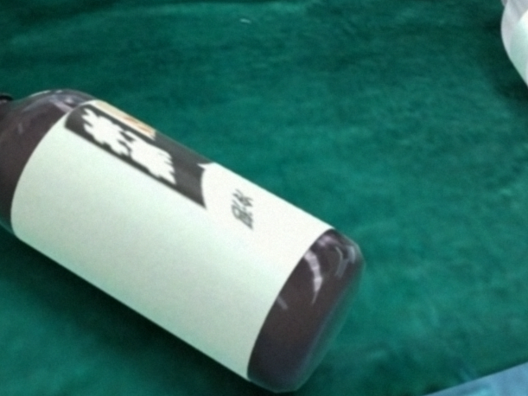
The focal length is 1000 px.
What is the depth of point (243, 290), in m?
0.355
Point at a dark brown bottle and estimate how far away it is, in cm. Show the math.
Location: (278, 325)
Edges: (114, 297), (201, 155)
Size in the image = sqrt((201 - 114)^2 + (297 - 155)^2) = 167 px
Actual size ≈ 6.3 cm
Depth = focal length * actual size / size in the image = 1000 * 6.3 / 167 = 37.7 cm
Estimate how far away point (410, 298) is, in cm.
45.1
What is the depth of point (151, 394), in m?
0.374
